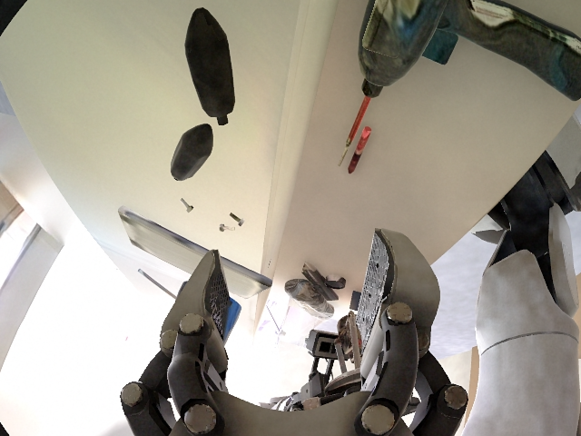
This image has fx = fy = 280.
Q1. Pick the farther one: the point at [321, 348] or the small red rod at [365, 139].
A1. The more distant is the point at [321, 348].

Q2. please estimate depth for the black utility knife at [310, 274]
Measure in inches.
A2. I'd estimate 22.1in.

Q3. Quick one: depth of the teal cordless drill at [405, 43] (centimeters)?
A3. I'd estimate 15.9cm.

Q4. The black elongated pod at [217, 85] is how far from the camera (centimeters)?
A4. The camera is 10.5cm from the black elongated pod at [217, 85].

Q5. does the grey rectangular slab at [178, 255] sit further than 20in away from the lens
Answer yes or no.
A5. no

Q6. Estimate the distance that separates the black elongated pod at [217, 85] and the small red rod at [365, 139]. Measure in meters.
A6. Estimated: 0.214m.

